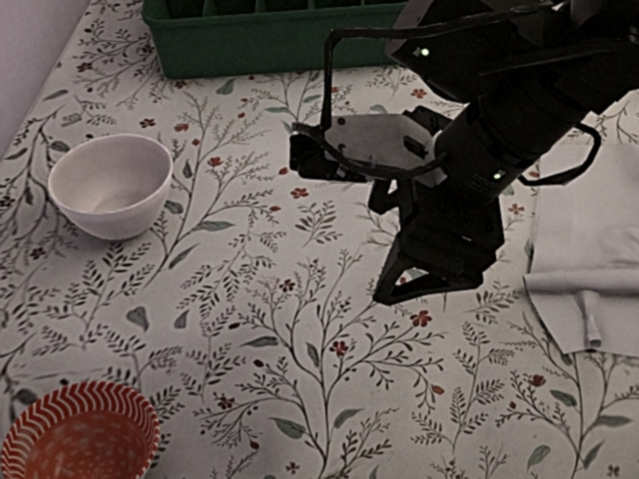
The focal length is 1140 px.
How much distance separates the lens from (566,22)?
2.293 feet

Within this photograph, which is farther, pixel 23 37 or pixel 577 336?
pixel 23 37

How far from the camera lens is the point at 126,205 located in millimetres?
1118

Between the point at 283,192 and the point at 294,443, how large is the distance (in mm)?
309

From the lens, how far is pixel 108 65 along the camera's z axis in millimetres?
1322

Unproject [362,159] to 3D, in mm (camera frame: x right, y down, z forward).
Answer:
(28, -52, 729)

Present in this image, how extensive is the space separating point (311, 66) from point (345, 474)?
54.4 cm

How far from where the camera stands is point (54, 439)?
0.889 metres

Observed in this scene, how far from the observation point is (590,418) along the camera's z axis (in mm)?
888

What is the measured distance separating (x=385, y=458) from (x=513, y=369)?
13.6 cm

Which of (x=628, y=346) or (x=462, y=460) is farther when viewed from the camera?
(x=628, y=346)

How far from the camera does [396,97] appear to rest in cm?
122.5

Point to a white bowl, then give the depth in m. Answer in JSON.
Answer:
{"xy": [106, 170], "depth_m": 1.123}

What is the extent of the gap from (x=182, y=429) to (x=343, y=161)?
12.14 inches

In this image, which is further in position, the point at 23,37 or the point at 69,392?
the point at 23,37

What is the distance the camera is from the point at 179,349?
981 mm

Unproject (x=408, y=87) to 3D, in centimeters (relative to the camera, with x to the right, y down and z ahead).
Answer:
(9.7, -16.5, 123.6)

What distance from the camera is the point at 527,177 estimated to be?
3.635 ft
